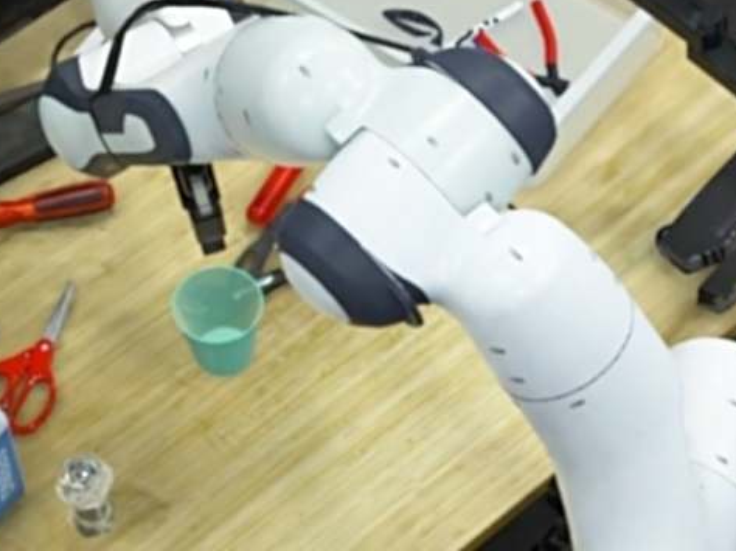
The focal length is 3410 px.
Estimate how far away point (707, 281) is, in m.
3.027
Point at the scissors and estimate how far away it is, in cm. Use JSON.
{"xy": [44, 346], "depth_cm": 302.5}
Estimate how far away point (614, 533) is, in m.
2.412
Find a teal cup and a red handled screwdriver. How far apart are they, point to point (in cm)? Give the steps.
Teal cup: at (213, 322), depth ≈ 303.2 cm
Red handled screwdriver: at (50, 200), depth ≈ 308.8 cm
Offset in the image plane ≈ 18.6 cm
Depth offset = 308.8 − 303.2 = 5.6 cm
Distance = √(offset in the image plane² + depth offset²) = √(18.6² + 5.6²) = 19.4 cm
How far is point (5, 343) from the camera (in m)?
3.039
